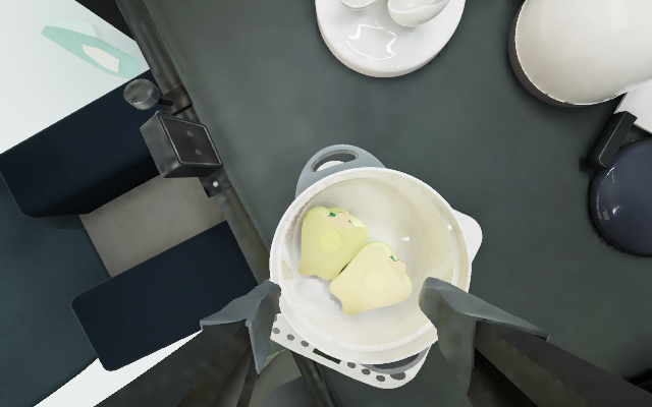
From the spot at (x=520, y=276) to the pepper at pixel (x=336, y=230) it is 8.1 inches.
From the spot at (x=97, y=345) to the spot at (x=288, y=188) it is 19.6 inches.
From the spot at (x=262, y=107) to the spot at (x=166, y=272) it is 13.6 inches.
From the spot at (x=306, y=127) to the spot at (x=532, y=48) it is 8.3 inches.
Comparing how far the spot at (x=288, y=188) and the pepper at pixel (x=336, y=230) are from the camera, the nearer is the pepper at pixel (x=336, y=230).
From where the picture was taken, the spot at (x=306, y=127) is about 8.2 inches away.
